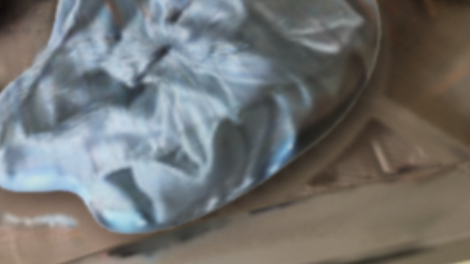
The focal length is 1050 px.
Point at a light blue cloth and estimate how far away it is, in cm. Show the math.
Position in the image: (192, 43)
Edge pixels: (12, 82), (356, 101)
Size in pixels = √((356 − 12)² + (101 − 82)²) = 345 px
Real size ≈ 16.4 cm
Depth = focal length × real size / size in pixels = 1050 × 16.4 / 345 = 49.9 cm
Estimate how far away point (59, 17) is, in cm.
52.2
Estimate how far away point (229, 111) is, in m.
0.480
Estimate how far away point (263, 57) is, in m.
0.495
